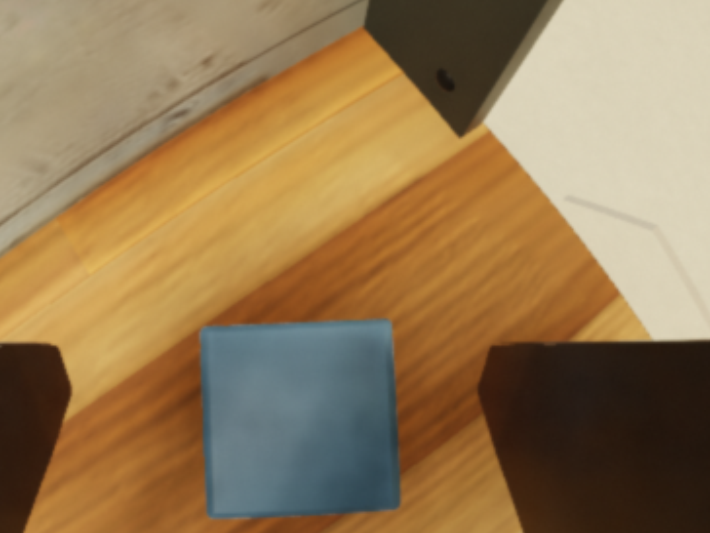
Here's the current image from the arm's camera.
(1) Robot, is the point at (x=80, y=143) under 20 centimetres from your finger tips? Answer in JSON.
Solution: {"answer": true}
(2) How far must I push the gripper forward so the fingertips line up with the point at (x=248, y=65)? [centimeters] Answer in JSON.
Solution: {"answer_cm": 8.1}
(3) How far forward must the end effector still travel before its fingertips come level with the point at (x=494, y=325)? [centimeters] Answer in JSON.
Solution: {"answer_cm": 4.0}
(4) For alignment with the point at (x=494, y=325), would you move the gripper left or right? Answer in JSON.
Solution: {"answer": "right"}
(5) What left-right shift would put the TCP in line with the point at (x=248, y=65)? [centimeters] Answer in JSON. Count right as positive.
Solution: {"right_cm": -0.7}
